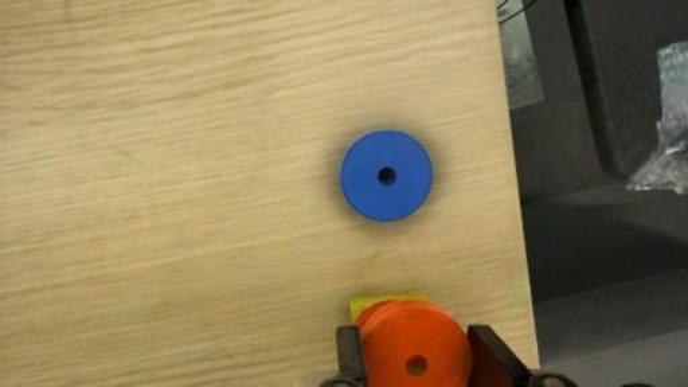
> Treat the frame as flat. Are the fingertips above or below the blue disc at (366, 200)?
Below.
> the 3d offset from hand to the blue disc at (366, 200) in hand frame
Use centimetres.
1.1 centimetres left, 4.4 centimetres up, 4.1 centimetres forward.
